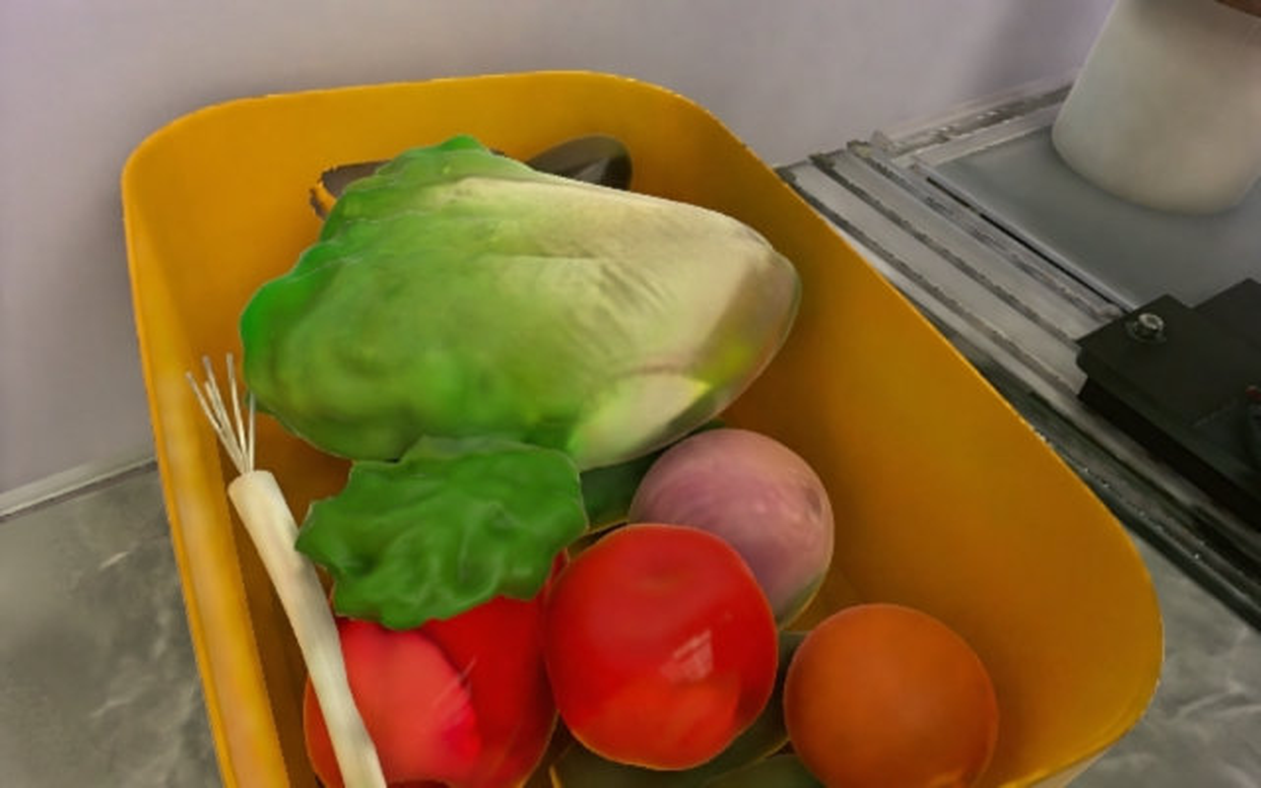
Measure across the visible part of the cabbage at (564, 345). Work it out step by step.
Real size ~ 14.1 cm
Endpoints: (297, 263), (736, 399)
Apparent size = sqrt((736 - 297)**2 + (399 - 263)**2) = 460 px
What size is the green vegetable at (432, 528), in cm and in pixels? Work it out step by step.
Real size ~ 7.7 cm
Endpoints: (309, 558), (581, 492)
Apparent size = sqrt((581 - 309)**2 + (558 - 492)**2) = 280 px
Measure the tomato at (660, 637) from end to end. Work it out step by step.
Real size ~ 6.4 cm
Endpoints: (660, 524), (660, 770)
Apparent size = 770 - 524 = 246 px
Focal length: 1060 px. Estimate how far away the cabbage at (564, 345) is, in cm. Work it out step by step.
Distance = focal length * real size / apparent size = 1060 * 14.1 / 460 = 32.5 cm
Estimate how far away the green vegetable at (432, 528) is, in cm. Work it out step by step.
Distance = focal length * real size / apparent size = 1060 * 7.7 / 280 = 29.1 cm
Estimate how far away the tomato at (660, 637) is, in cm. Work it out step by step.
Distance = focal length * real size / apparent size = 1060 * 6.4 / 246 = 27.6 cm
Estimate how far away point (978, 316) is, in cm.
51.3
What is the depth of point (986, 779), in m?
0.295
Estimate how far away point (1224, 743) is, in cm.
35.3
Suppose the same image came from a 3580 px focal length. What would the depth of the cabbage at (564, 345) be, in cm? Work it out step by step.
Distance = focal length * real size / apparent size = 3580 * 14.1 / 460 = 109.7 cm
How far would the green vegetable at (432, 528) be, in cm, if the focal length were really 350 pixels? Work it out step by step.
Distance = focal length * real size / apparent size = 350 * 7.7 / 280 = 9.6 cm
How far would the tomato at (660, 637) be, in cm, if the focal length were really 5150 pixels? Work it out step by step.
Distance = focal length * real size / apparent size = 5150 * 6.4 / 246 = 134.0 cm
